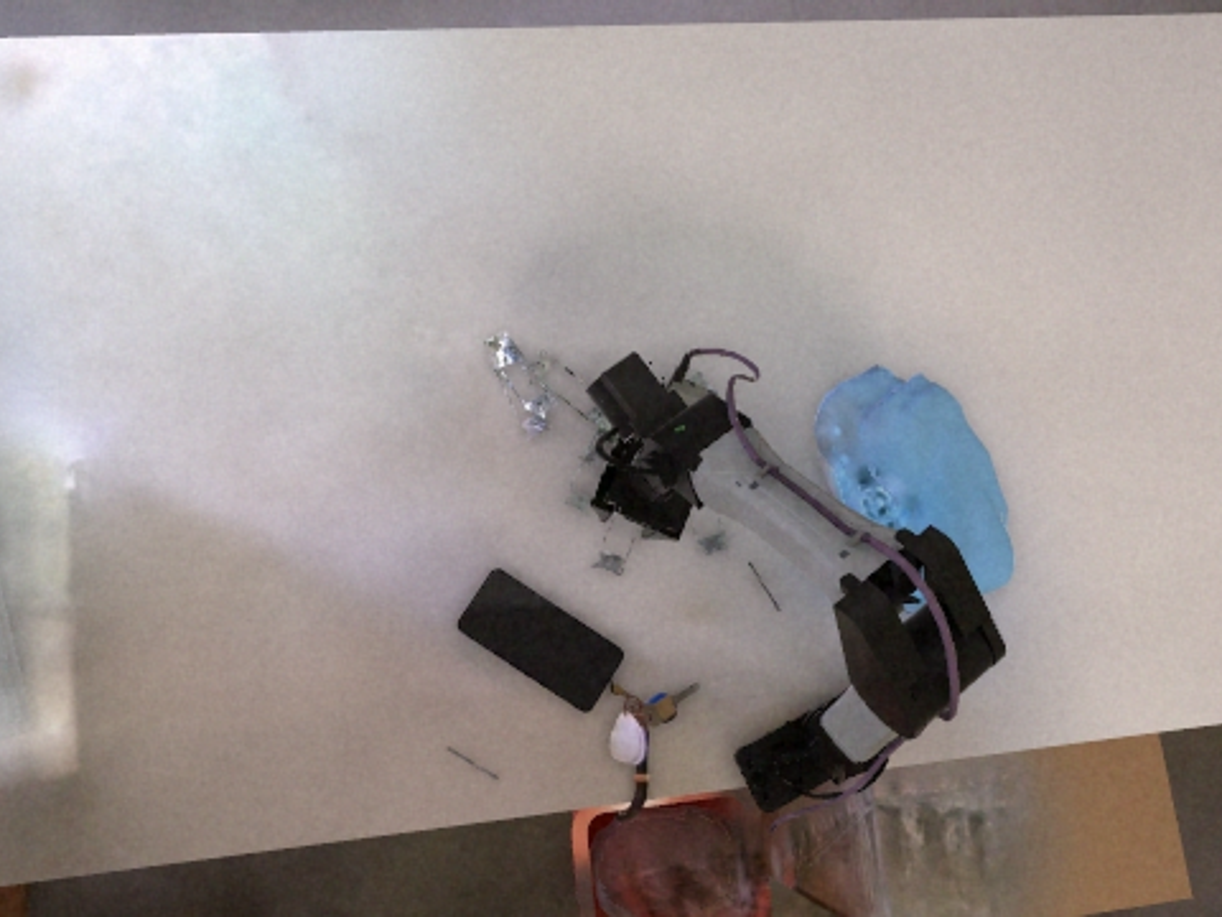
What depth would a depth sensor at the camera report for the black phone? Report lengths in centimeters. About 106.8cm.
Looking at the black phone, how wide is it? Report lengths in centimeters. About 7.7cm.
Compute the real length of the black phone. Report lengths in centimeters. About 16.5cm.
